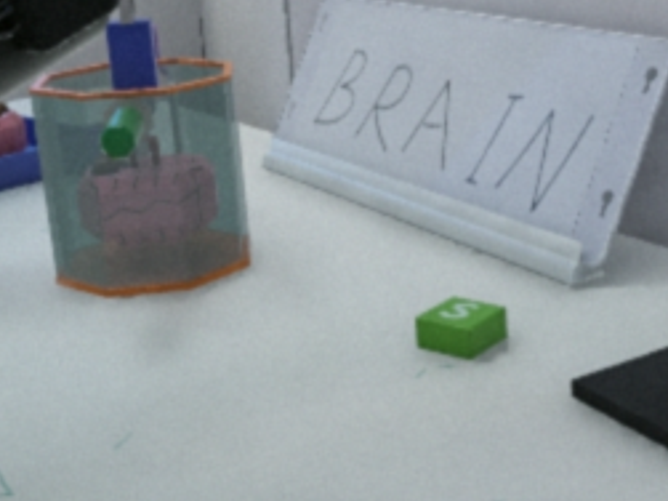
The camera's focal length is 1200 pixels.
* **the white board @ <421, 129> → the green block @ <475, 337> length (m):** 0.24
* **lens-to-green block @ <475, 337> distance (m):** 0.51
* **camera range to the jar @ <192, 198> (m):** 0.62
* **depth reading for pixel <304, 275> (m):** 0.64
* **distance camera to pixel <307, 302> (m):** 0.60
